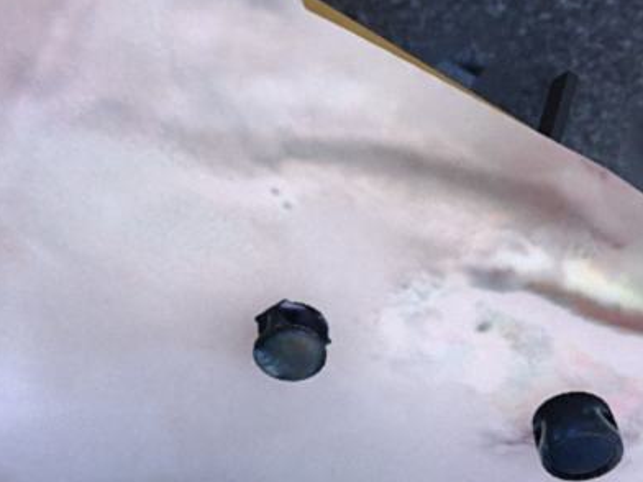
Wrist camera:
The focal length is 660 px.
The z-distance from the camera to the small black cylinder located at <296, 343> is 11.5 cm.
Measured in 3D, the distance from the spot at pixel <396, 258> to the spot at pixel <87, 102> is 5.4 cm.
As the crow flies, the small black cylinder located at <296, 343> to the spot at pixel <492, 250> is 3.8 cm.
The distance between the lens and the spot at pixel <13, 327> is 12.8 cm.
